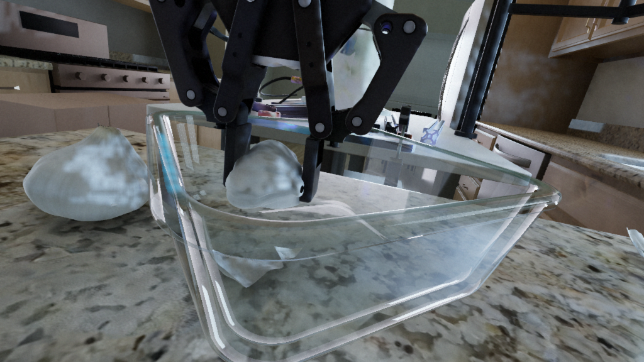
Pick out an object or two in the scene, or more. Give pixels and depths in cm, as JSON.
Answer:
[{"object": "white garlic bulb", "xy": [259, 173], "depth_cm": 15.3}, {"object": "white garlic peel", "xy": [639, 239], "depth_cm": 21.8}]

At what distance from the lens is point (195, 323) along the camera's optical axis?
0.109 metres

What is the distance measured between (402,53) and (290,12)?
57mm

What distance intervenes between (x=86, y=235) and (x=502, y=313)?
0.693 feet

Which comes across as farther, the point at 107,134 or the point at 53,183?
the point at 107,134

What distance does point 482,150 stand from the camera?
0.617 m

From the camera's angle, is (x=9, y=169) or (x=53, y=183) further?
(x=9, y=169)

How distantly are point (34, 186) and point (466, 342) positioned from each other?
0.673 ft

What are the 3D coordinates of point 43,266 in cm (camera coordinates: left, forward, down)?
(12.0, 12.6, 3.7)

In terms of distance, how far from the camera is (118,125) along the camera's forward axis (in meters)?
1.237

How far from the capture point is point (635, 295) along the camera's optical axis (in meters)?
0.171

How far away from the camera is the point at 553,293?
0.527ft

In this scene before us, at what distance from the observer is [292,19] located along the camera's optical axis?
0.458 feet

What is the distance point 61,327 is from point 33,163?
0.653ft

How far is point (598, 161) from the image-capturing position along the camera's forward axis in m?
0.804

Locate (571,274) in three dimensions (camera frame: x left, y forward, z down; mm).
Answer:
(-158, 184, 59)

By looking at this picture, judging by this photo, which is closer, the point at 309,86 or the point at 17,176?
the point at 309,86

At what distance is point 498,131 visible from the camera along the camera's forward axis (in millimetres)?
1601
